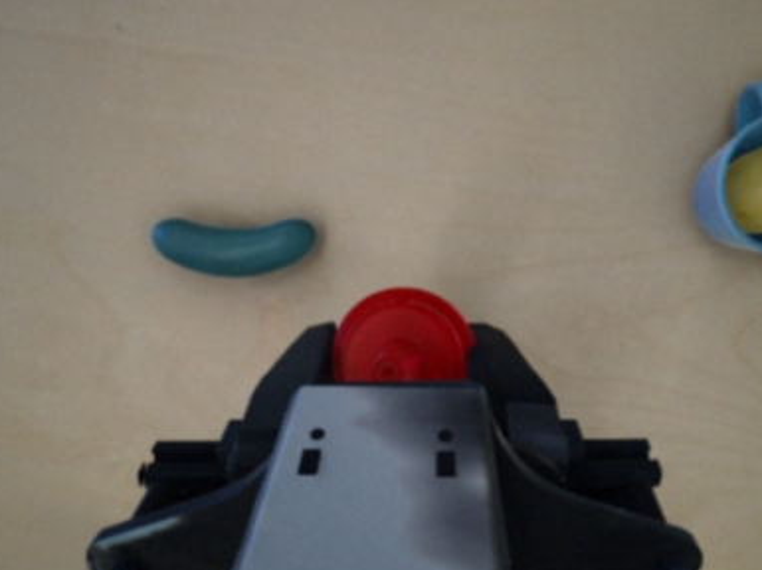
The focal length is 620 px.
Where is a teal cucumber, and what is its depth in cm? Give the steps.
Location: (173, 232)
Endpoints: (154, 248), (312, 248)
Apparent size = 312 - 154 = 158 px
True size: about 6.7 cm
Depth = focal length * true size / apparent size = 620 * 6.7 / 158 = 26.3 cm
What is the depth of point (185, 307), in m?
0.289
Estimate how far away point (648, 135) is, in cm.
28.4
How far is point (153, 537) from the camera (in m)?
0.100
